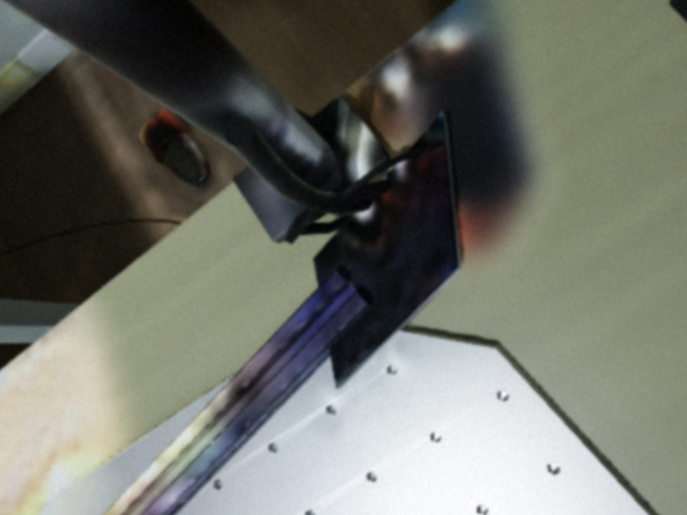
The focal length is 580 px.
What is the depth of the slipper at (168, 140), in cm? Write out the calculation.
Real size ≈ 20.5 cm
Endpoints: (149, 117), (205, 184)
Size in the image = sqrt((205 - 149)^2 + (184 - 117)^2) = 87 px
Depth = focal length * real size / size in the image = 580 * 20.5 / 87 = 136.7 cm
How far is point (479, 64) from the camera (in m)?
0.331
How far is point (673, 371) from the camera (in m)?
0.281
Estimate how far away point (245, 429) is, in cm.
30.5
